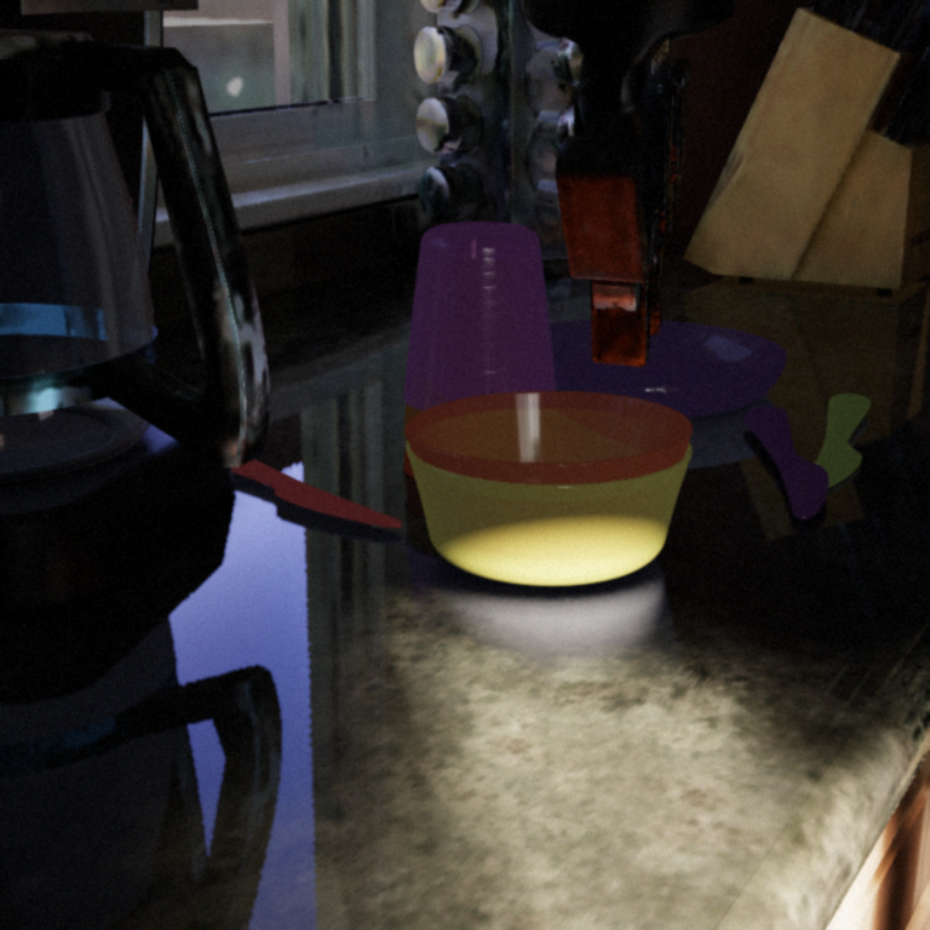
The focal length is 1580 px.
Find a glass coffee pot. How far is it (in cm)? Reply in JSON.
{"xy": [68, 337], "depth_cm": 63.4}
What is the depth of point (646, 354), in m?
0.604
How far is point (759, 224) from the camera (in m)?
1.276
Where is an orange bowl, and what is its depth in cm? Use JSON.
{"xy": [614, 431], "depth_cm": 70.7}
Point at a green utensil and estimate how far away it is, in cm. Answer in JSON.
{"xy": [838, 422], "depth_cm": 85.5}
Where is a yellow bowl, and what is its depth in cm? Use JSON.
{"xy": [600, 514], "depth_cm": 61.7}
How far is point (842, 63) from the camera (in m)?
1.212
